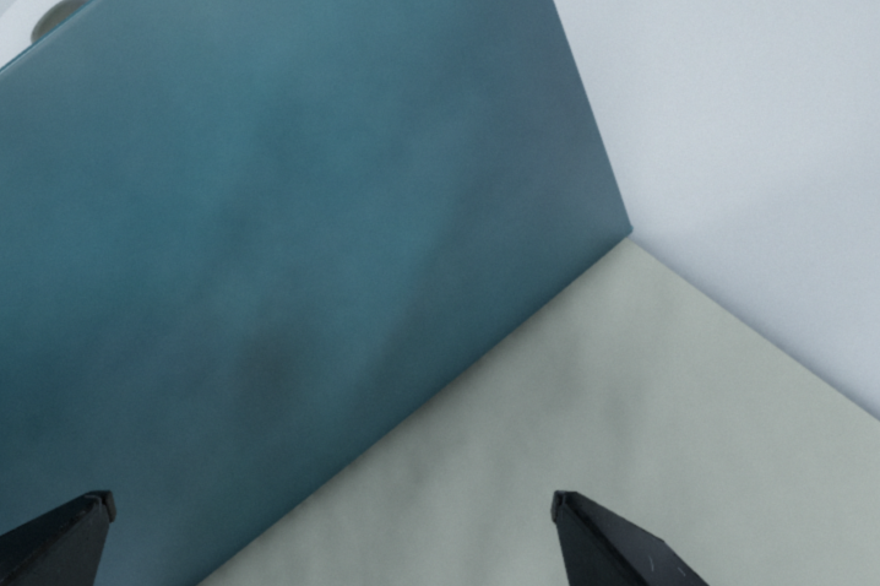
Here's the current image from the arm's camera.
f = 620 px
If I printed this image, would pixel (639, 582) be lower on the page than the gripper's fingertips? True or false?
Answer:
True.
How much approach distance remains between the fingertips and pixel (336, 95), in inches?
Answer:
3.2 inches.
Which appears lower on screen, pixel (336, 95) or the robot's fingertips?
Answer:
The robot's fingertips.
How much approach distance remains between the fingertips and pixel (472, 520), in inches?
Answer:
2.3 inches.
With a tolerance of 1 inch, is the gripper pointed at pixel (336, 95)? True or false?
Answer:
False.
